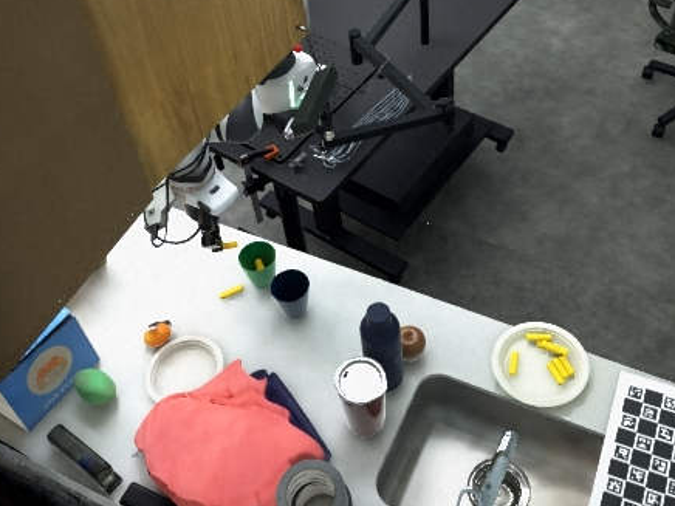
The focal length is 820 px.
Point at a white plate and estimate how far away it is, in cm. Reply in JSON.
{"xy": [533, 370], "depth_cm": 156.1}
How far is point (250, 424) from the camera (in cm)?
146.9
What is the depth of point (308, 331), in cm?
166.0
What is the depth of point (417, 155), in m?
2.795
